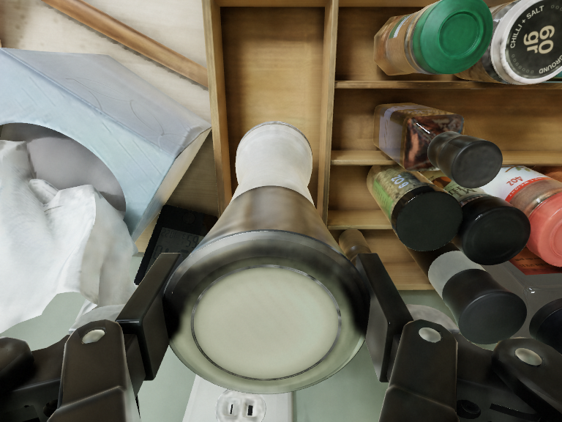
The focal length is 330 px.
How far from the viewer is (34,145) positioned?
0.710 feet

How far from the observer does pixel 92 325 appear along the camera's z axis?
0.079m

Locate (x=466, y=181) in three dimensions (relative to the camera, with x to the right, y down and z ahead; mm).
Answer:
(104, -17, 187)

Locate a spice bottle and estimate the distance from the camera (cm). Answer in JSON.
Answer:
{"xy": [397, 33], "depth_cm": 23.1}

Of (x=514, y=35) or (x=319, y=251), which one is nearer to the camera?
(x=319, y=251)

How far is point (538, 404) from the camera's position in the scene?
0.208ft

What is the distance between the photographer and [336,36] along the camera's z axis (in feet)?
0.827

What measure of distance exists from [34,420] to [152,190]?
157 mm

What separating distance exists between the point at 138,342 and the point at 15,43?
346 mm

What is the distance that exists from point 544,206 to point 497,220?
0.035 m

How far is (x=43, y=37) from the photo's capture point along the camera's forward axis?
11.75 inches

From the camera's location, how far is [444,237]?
251 millimetres

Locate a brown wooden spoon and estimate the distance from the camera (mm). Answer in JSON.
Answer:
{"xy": [107, 28], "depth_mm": 285}

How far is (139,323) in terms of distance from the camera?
0.280 ft

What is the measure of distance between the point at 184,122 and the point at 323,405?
24.3 cm

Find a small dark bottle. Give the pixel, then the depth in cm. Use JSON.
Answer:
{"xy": [418, 138], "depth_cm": 22.5}

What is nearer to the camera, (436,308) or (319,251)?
(319,251)

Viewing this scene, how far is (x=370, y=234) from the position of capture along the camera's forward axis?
0.366 metres

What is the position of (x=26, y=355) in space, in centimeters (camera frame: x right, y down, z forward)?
(-5.5, 3.1, 7.3)

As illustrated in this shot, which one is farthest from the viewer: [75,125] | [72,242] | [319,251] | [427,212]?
[427,212]
